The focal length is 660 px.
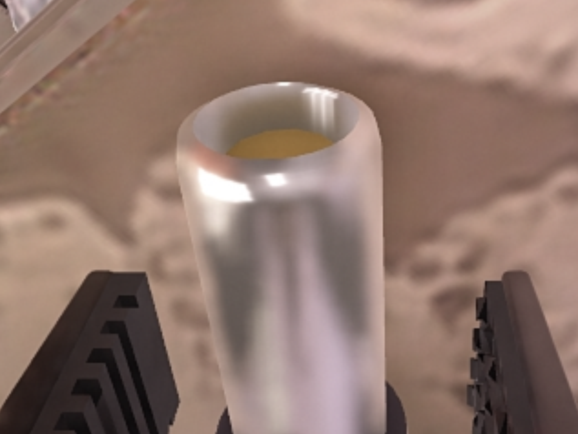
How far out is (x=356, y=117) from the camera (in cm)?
7.2

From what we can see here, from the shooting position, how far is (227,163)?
6.6cm

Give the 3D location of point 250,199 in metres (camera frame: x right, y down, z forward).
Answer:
(-0.004, -0.002, 0.066)

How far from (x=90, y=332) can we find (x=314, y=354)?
0.025 m

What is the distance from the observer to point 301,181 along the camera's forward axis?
2.55 inches

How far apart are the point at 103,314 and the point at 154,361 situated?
0.039 ft

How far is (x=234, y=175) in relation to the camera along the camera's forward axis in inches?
2.57

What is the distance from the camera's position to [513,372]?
0.219ft

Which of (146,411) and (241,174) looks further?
(146,411)

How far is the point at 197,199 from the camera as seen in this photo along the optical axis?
0.070 metres

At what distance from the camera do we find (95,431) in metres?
0.071

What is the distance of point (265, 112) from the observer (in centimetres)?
8.1

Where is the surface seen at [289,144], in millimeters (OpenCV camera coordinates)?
(0, -8, 77)

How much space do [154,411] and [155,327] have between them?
1.0 cm

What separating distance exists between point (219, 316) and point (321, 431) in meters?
0.021

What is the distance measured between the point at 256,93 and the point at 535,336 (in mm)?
42

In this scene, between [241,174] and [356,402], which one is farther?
[356,402]

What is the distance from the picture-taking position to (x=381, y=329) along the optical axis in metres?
0.086

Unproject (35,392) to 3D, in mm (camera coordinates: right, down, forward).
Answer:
(-25, 17, 71)
